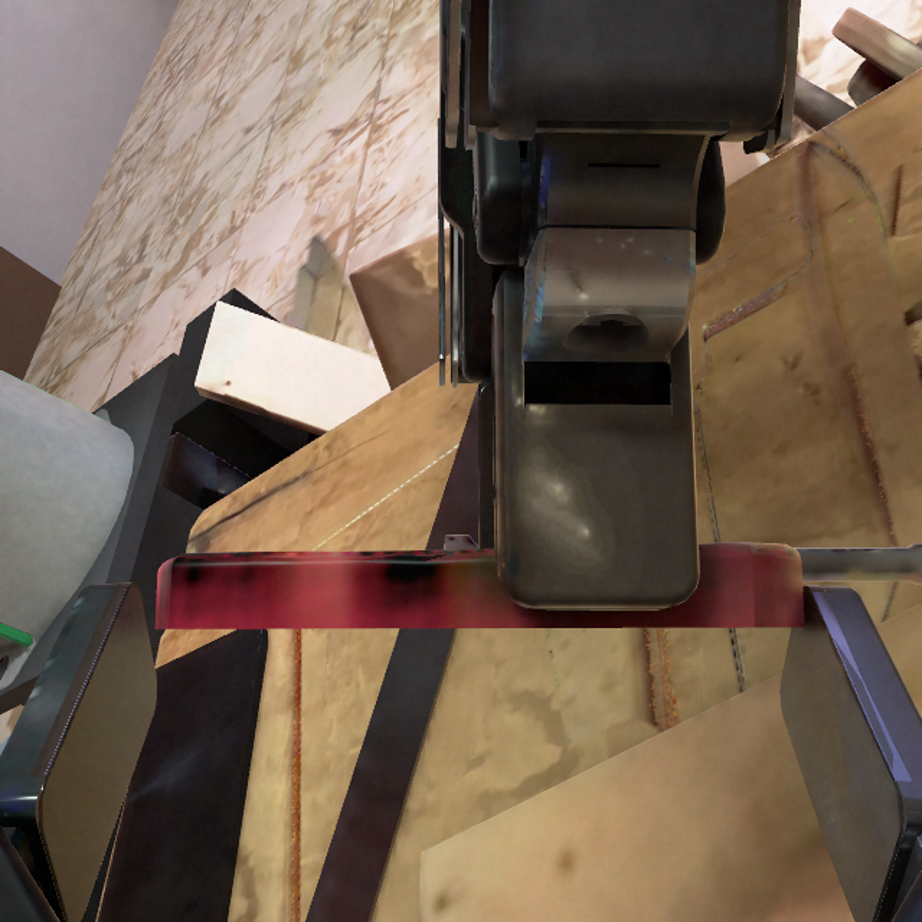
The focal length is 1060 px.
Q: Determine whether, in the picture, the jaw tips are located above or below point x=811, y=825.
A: In the picture, the jaw tips are above point x=811, y=825.
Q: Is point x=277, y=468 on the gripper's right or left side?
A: My answer: left.
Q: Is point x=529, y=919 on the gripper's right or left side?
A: My answer: right.
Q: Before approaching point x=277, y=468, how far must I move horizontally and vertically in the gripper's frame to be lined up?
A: It's 8.1 centimeters to the left and 15.1 centimeters down in the gripper's frame.
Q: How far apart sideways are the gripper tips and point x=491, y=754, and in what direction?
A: I'd say 0.7 centimeters to the right.
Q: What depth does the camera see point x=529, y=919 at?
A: I'd say 24.2 centimeters.
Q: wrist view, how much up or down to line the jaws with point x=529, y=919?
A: Move 12.2 centimeters down.
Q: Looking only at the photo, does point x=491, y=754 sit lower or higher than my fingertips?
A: In the photo, point x=491, y=754 appears lower than the fingertips.
